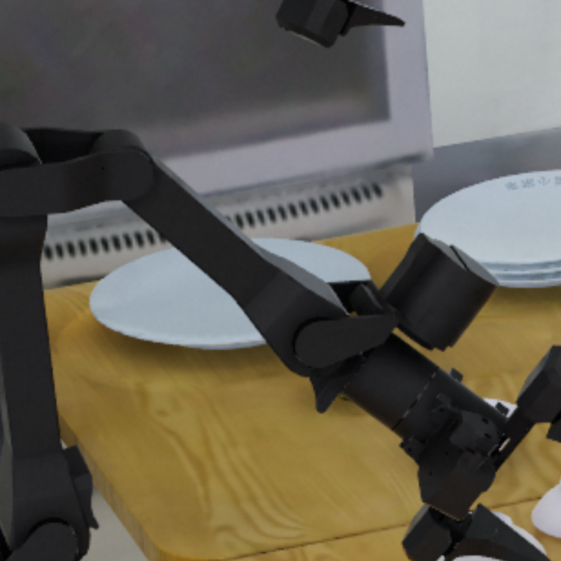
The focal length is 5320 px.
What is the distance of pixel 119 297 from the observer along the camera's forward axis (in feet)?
14.459

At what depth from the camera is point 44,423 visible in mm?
3714

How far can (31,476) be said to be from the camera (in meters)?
3.719

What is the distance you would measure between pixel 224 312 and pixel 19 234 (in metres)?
0.754

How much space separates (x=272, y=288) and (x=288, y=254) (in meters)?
0.754

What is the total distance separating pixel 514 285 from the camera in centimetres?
440.8

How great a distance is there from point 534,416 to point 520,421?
0.034 meters

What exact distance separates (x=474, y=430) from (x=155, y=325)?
0.709 m

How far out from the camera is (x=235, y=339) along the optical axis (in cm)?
430.9

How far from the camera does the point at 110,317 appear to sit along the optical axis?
14.298 ft

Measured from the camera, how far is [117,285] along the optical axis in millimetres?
4426

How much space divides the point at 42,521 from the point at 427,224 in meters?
0.822

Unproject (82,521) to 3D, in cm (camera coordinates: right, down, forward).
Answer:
(-13.8, 16.9, 372.9)

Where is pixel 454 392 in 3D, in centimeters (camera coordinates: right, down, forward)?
(12.3, 7.9, 375.9)

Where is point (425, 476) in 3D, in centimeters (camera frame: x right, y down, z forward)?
(10.2, 13.7, 373.4)

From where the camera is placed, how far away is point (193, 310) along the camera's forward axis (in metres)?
4.394

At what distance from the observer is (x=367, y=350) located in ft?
12.319

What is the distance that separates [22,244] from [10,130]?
0.081 m
